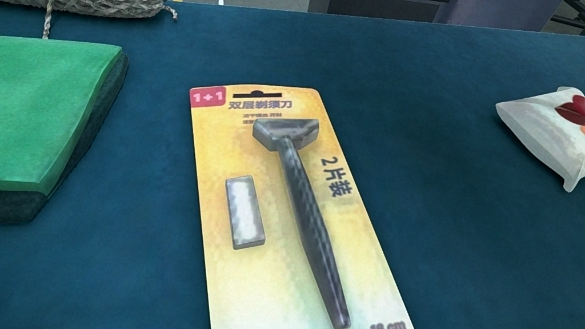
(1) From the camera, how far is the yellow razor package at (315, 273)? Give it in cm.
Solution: Approximately 17.2 cm
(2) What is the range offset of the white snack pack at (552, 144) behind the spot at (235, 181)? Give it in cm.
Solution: Approximately 5.6 cm
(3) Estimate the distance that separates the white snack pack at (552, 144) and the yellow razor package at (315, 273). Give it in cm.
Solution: Approximately 20.7 cm
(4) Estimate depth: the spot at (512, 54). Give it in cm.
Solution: Approximately 38.8 cm
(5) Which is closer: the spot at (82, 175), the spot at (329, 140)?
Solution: The spot at (82, 175)
